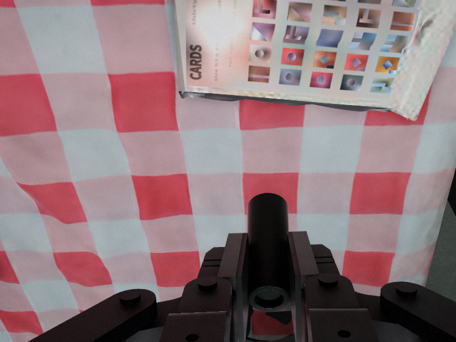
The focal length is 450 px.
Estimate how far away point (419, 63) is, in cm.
26.5
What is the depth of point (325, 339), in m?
0.082
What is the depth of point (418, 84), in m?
0.273
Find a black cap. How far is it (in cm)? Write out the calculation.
Location: (268, 263)
Endpoints: (248, 252), (287, 252)
Apparent size = 287 − 248 = 39 px
True size ≈ 1.3 cm
Depth = focal length × true size ÷ apparent size = 450 × 1.3 ÷ 39 = 15.0 cm
